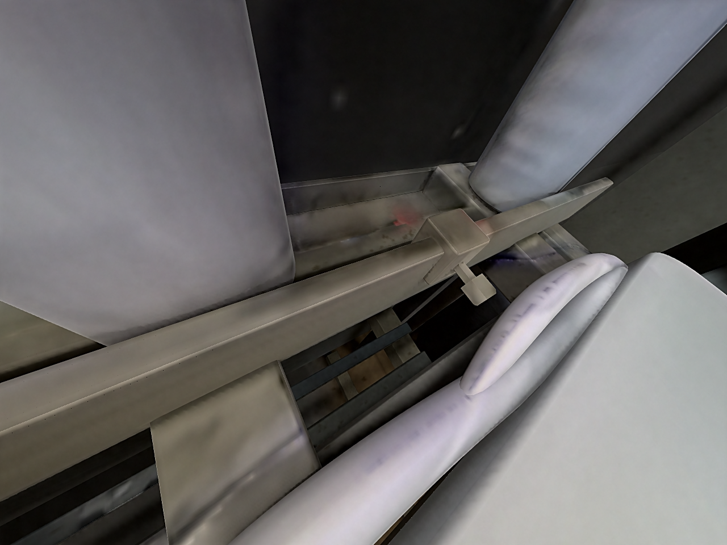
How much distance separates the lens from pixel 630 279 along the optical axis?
0.14 metres

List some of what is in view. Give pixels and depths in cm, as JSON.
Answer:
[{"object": "rail", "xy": [221, 343], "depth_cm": 4.9}]

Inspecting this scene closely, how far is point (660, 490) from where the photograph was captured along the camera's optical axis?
0.232 ft

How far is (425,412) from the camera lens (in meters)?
0.07

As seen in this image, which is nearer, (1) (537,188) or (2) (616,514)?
(2) (616,514)

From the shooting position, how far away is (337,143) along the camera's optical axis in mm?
147

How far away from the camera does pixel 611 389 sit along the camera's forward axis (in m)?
0.09

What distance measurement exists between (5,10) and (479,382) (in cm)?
11.0

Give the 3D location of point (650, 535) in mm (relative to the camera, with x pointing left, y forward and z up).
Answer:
(-80, 63, -74)

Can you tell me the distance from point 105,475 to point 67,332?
809 millimetres

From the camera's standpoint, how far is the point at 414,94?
0.15 metres

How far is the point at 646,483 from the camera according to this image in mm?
71

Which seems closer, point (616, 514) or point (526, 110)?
point (616, 514)

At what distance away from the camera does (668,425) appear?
0.09m

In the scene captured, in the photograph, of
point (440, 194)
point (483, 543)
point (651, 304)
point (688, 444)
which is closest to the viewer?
point (483, 543)

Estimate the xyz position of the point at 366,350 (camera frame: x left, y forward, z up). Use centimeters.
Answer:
(-0.4, 32.5, -11.3)

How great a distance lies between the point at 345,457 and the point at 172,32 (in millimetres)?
88

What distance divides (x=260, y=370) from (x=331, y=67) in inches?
5.57
